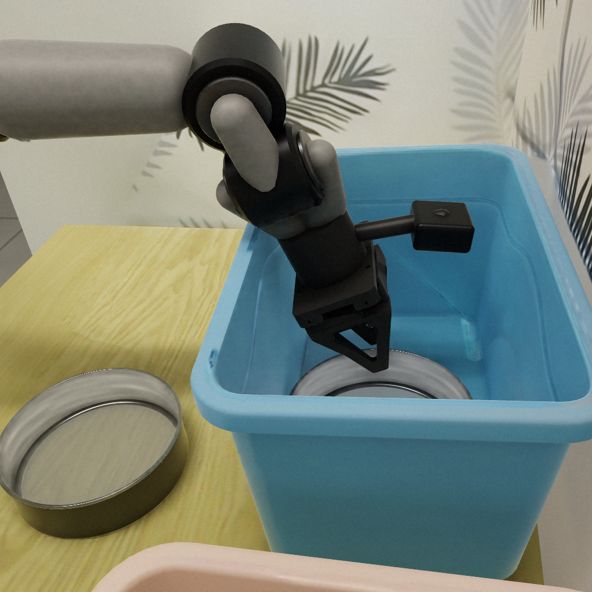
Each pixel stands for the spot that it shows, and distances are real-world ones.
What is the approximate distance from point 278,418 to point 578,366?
16.1 cm

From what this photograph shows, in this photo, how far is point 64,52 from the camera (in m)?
0.376

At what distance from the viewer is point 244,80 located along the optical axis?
1.205 feet

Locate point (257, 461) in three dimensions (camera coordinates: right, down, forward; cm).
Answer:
(-2.2, 9.3, 35.5)

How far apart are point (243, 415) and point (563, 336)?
0.189 metres

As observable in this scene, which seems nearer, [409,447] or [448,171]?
[409,447]

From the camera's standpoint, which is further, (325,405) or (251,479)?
(251,479)

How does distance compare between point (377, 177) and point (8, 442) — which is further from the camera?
point (377, 177)

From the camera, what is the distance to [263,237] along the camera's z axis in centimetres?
46.9

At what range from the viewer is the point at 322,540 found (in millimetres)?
401

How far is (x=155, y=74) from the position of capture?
37.6 cm

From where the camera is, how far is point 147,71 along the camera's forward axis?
0.376 metres

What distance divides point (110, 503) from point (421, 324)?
1.110 ft

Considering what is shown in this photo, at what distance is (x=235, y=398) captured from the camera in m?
0.319

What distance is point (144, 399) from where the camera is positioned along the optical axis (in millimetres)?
579

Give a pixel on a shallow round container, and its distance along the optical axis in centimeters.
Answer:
(93, 473), 51.8 centimeters

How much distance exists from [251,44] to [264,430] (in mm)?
230

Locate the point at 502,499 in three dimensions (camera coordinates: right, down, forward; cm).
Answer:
(11.5, 11.3, 35.1)
